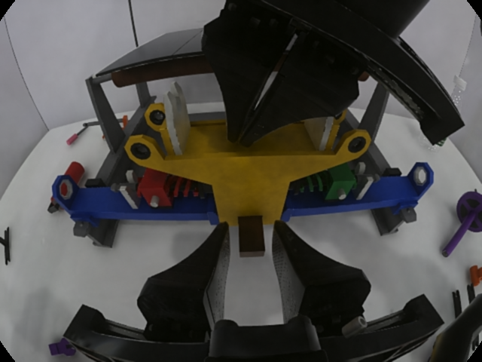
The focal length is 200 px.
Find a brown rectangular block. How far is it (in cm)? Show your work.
Pixel: (251, 237)
Edge pixels: (251, 216), (251, 257)
Apparent span = 257 − 216 = 41 px
Real span ≈ 3.0 cm
Depth = focal length × real span / apparent span = 200 × 3.0 / 41 = 14.6 cm
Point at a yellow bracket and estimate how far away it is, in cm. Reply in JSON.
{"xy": [260, 171], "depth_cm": 11.3}
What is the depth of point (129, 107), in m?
0.390
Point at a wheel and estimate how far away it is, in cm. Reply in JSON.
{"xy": [463, 215], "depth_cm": 17.2}
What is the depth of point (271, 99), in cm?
6.5
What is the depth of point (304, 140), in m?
0.116
